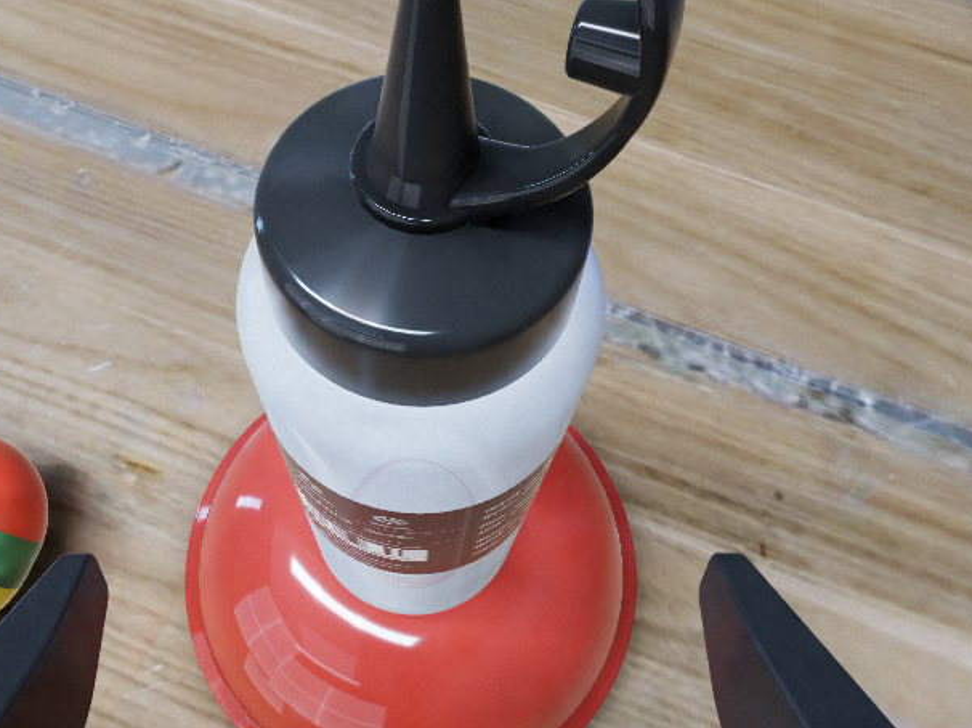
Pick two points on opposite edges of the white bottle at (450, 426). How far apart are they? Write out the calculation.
True size ≈ 4.9 cm
Edges: (269, 422), (566, 429)
Size in pixels = √((566 - 269)² + (429 - 422)²) = 297 px
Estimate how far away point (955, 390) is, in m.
0.35
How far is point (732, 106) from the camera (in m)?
0.41
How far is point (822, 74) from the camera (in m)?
0.41
